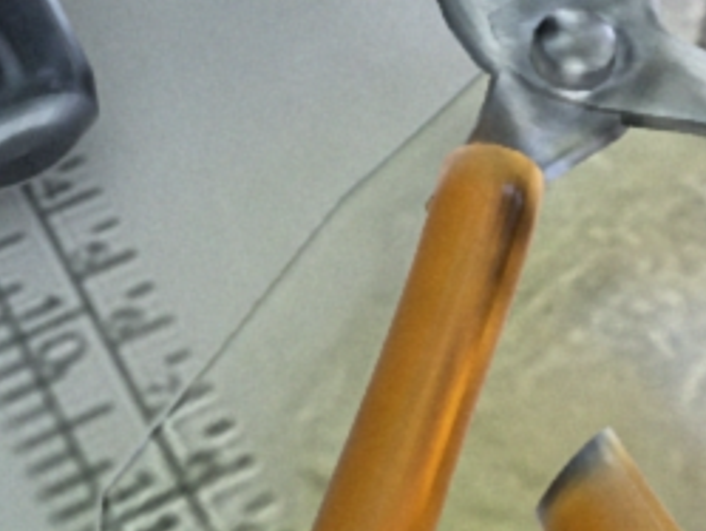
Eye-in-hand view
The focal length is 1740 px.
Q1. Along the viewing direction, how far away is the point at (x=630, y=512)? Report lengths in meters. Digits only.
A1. 0.121

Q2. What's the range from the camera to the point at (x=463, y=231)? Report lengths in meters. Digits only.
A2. 0.132

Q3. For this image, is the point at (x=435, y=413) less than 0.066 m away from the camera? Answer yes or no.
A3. no

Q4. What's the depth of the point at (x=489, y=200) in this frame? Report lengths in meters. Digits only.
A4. 0.133

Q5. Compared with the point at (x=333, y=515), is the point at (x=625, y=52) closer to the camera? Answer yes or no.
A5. no

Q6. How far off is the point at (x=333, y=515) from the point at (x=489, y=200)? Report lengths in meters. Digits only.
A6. 0.028

